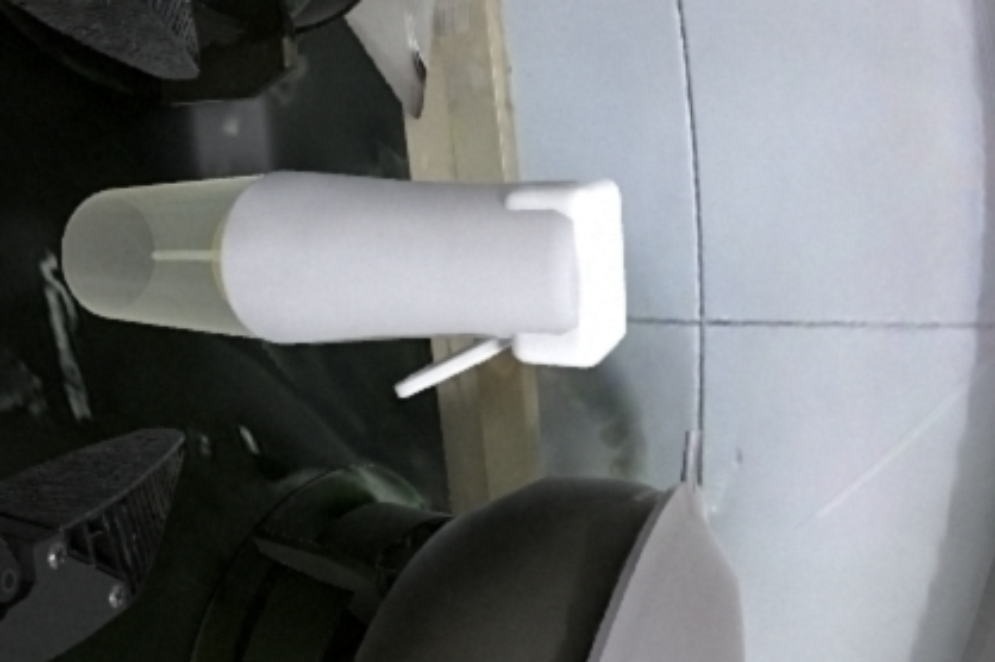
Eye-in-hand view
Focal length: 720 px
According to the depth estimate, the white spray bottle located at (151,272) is 20.6cm from the camera.
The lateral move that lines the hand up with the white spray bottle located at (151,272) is 2.0cm left.
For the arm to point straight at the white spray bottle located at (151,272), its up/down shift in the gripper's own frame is 0.5cm down.
